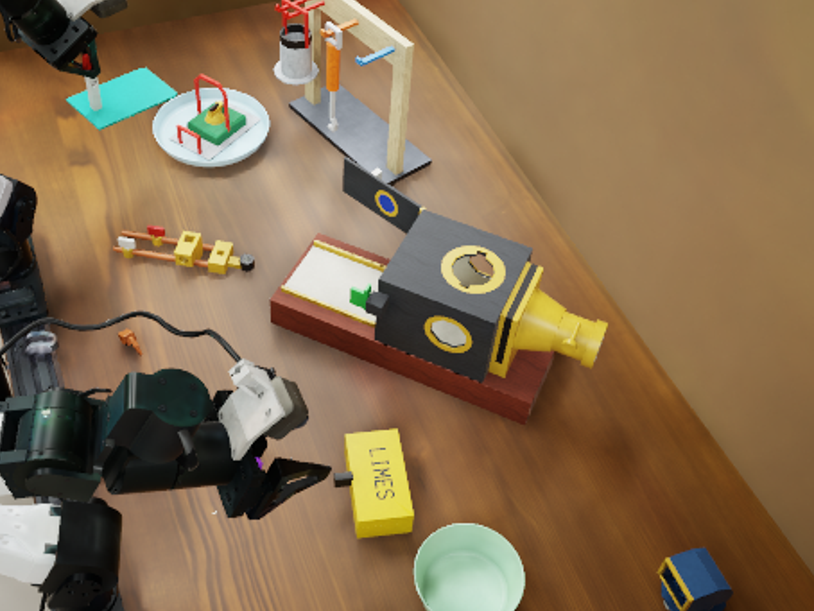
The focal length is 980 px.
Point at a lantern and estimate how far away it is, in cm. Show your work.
Pixel: (449, 337)
Edges: (314, 240), (552, 363)
Size in pixels = √((552 - 314)² + (363 - 240)²) = 268 px
Physical size ≈ 36.7 cm
Distance from the camera = focal length · physical size / size in pixels = 980 · 36.7 / 268 = 134.2 cm
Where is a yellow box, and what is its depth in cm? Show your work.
Pixel: (373, 507)
Edges: (361, 431), (380, 535)
Size in pixels = √((380 - 361)² + (535 - 431)²) = 106 px
Physical size ≈ 12.4 cm
Distance from the camera = focal length · physical size / size in pixels = 980 · 12.4 / 106 = 114.6 cm
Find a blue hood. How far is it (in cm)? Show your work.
Pixel: (685, 592)
Edges: (663, 602), (722, 573)
Size in pixels = √((722 - 663)² + (602 - 573)²) = 66 px
Physical size ≈ 7.5 cm
Distance from the camera = focal length · physical size / size in pixels = 980 · 7.5 / 66 = 111.4 cm
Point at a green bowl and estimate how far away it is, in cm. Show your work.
Pixel: (447, 567)
Edges: (421, 600), (516, 553)
Size in pixels = √((516 - 421)² + (600 - 553)²) = 106 px
Physical size ≈ 11.6 cm
Distance from the camera = focal length · physical size / size in pixels = 980 · 11.6 / 106 = 107.2 cm
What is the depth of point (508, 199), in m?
1.53
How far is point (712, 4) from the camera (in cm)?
105.1
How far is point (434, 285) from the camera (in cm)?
117.7
